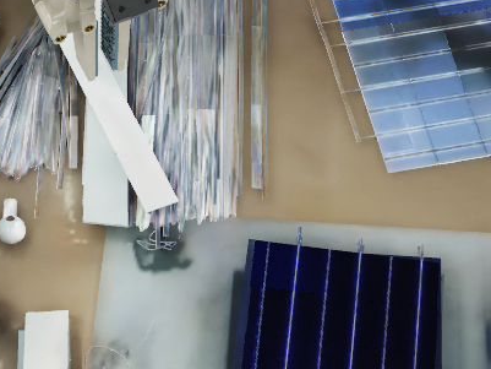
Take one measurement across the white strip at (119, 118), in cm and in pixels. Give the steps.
Real span ≈ 2.1 cm
Edge pixels: (103, 128), (132, 112)
Apparent span = √((132 - 103)² + (128 - 112)²) = 33 px
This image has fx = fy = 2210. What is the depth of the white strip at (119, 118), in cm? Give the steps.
Depth = focal length · real span / apparent span = 2210 · 2.1 / 33 = 140.6 cm
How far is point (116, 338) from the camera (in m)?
1.284
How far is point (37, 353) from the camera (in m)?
1.260
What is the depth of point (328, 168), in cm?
135.6
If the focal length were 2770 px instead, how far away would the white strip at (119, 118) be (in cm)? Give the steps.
Depth = focal length · real span / apparent span = 2770 · 2.1 / 33 = 176.3 cm
